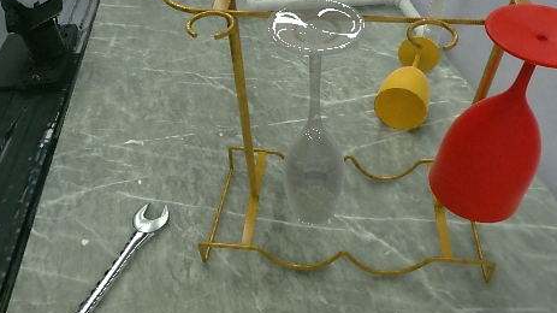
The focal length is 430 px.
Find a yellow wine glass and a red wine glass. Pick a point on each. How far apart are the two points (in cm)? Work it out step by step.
Yellow wine glass: at (397, 100), depth ≈ 74.5 cm
Red wine glass: at (509, 155), depth ≈ 33.1 cm
Offset across the image ≈ 6.3 cm
Depth offset = 74.5 − 33.1 = 41.4 cm
Total distance = √(offset across the image² + depth offset²) = √(6.3² + 41.4²) = 41.9 cm
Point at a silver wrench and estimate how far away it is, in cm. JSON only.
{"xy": [149, 225], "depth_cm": 56.5}
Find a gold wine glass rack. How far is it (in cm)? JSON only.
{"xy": [220, 3], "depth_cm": 33.1}
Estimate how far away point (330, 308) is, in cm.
49.5
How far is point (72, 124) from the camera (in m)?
0.717
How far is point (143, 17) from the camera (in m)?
0.967
